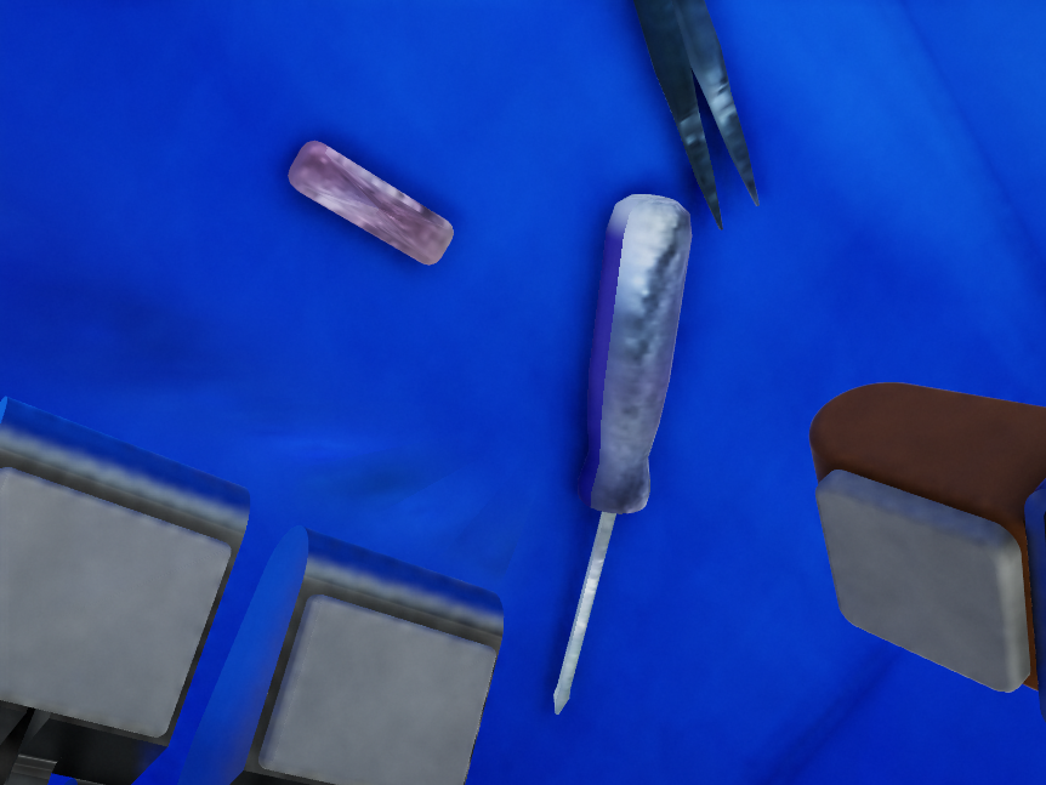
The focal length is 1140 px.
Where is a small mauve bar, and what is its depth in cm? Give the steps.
Location: (363, 192)
Endpoints: (294, 157), (446, 248)
Apparent size = sqrt((446 - 294)**2 + (248 - 157)**2) = 177 px
Real size ~ 4.8 cm
Depth = focal length * real size / apparent size = 1140 * 4.8 / 177 = 30.9 cm
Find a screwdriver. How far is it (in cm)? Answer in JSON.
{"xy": [642, 261], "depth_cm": 34.0}
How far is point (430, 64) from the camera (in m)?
0.307
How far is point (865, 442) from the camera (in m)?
0.126
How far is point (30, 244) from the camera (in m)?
0.277
